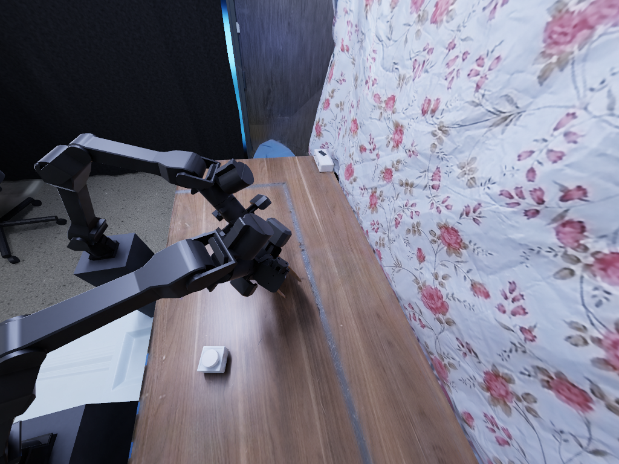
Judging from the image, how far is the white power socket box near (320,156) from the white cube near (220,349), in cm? 93.3 centimetres.
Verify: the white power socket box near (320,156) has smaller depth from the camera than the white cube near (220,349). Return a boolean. False
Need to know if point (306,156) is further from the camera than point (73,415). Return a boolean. True
